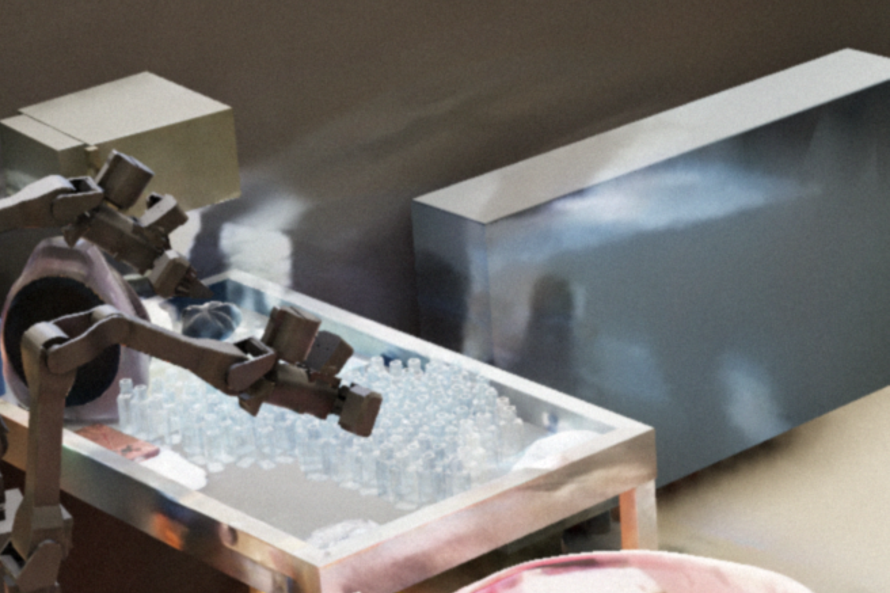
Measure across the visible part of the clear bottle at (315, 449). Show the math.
Real size ≈ 8.2 cm
Endpoints: (313, 423), (318, 480)
Size in pixels = √((318 − 313)² + (480 − 423)²) = 57 px
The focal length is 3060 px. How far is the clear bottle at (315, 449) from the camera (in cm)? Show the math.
Depth = focal length × real size / size in pixels = 3060 × 8.2 / 57 = 440.2 cm
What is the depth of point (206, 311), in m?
4.905
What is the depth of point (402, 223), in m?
5.286
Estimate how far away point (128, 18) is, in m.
4.821
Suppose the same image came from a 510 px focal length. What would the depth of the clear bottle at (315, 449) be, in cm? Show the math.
Depth = focal length × real size / size in pixels = 510 × 8.2 / 57 = 73.4 cm
